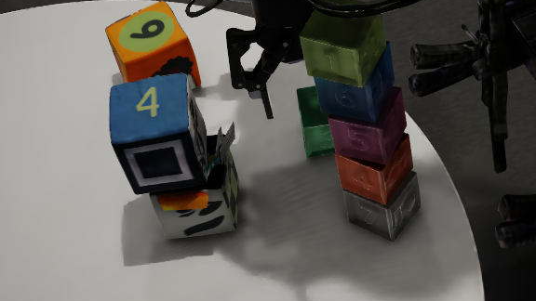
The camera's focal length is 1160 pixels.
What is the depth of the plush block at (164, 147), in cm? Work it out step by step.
Actual span ≈ 11.2 cm
Edge pixels: (136, 80), (181, 187)
Span in the image = √((181 − 136)² + (187 − 80)²) = 116 px
Depth = focal length × actual span / span in the image = 1160 × 11.2 / 116 = 112.0 cm
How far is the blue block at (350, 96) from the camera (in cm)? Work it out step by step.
Actual span ≈ 7.4 cm
Edge pixels: (321, 111), (393, 75)
Span in the image = √((393 − 321)² + (111 − 75)²) = 80 px
Depth = focal length × actual span / span in the image = 1160 × 7.4 / 80 = 107.3 cm
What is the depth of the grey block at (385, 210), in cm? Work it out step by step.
Actual span ≈ 7.5 cm
Edge pixels: (348, 220), (420, 201)
Span in the image = √((420 − 348)² + (220 − 201)²) = 74 px
Depth = focal length × actual span / span in the image = 1160 × 7.5 / 74 = 117.6 cm
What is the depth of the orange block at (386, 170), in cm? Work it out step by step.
Actual span ≈ 7.3 cm
Edge pixels: (340, 184), (412, 163)
Span in the image = √((412 − 340)² + (184 − 163)²) = 75 px
Depth = focal length × actual span / span in the image = 1160 × 7.3 / 75 = 112.9 cm
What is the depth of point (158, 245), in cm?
119.9
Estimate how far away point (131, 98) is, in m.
1.112
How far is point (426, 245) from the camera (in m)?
1.142
